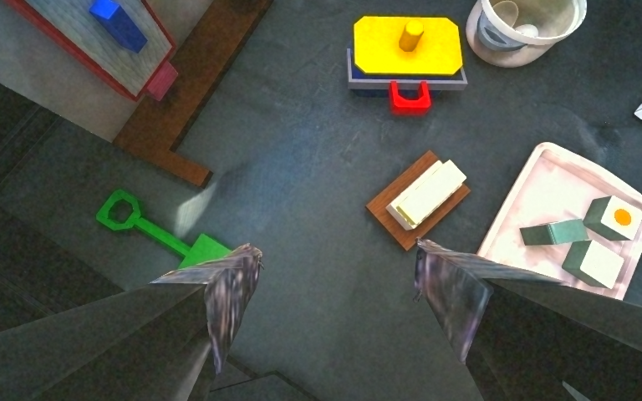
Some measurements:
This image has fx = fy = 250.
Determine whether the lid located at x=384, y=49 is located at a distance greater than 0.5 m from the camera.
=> No
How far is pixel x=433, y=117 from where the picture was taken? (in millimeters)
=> 321 mm
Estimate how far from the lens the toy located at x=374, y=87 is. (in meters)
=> 0.289 m
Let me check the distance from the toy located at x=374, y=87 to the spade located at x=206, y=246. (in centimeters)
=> 25.8 cm
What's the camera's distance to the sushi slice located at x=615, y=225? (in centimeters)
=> 27.1 cm
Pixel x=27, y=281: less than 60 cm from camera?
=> Yes
